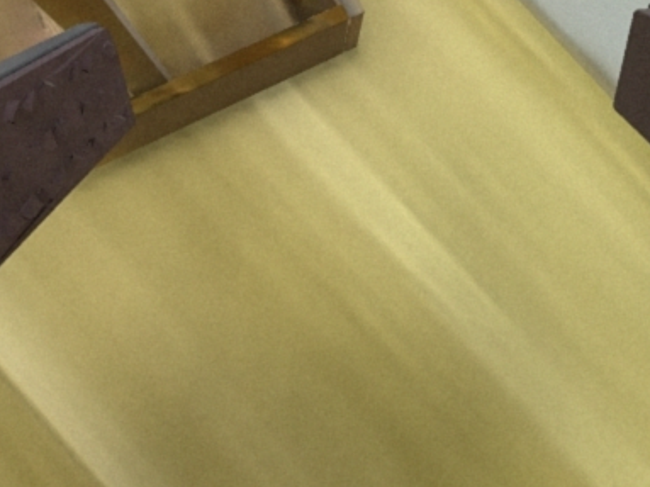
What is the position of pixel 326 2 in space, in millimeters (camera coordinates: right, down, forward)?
(1, -106, 206)

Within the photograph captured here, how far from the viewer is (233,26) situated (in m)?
0.216

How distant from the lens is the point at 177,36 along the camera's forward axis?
21.5 cm

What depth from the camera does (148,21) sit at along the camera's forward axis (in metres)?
0.215

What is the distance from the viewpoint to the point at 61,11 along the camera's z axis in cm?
12.3

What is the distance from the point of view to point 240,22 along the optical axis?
8.50 inches

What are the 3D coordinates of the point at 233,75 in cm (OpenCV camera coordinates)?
(-3.4, -6.6, 18.9)

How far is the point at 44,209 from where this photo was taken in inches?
3.03

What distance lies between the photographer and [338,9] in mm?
186

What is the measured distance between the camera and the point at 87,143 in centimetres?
8.7

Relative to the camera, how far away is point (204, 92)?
0.192m
